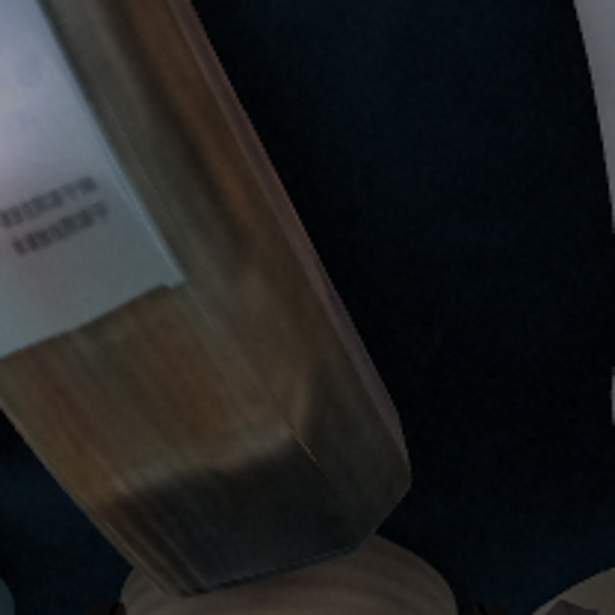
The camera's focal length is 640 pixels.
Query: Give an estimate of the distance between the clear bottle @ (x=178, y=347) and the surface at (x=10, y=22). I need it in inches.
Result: 2.1
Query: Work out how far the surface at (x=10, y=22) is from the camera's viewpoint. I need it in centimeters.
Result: 7.4
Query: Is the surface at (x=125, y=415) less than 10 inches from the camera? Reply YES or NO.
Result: YES.
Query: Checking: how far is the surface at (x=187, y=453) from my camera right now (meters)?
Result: 0.105
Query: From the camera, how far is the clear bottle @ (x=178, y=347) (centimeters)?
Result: 9.5
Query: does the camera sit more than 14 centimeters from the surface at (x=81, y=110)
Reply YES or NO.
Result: NO.
